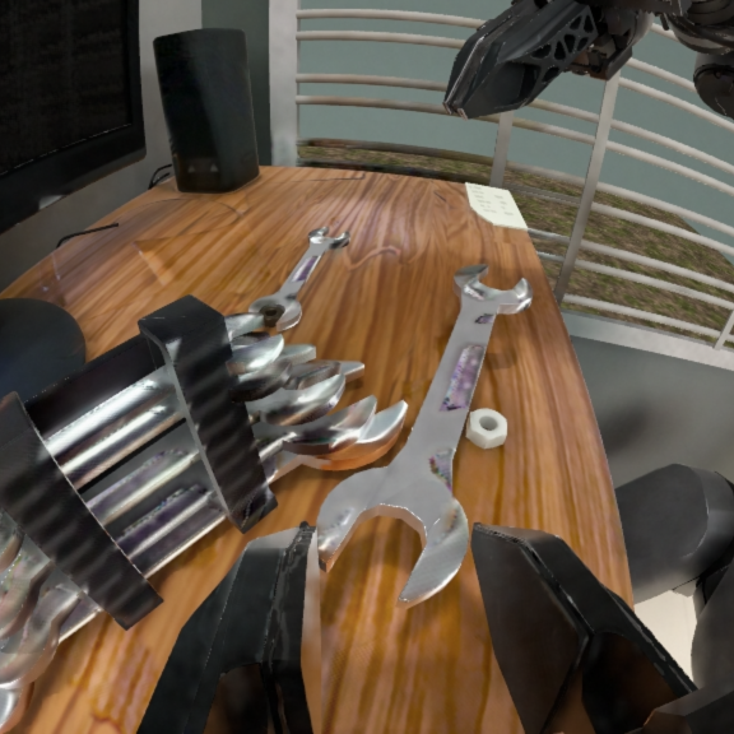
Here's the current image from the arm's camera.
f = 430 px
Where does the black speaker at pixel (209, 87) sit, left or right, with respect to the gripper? left
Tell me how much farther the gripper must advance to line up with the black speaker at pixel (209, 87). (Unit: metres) 0.255
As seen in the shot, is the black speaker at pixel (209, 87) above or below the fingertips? above
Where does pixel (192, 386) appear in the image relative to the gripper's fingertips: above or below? above
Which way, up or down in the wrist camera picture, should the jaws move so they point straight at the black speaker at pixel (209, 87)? up
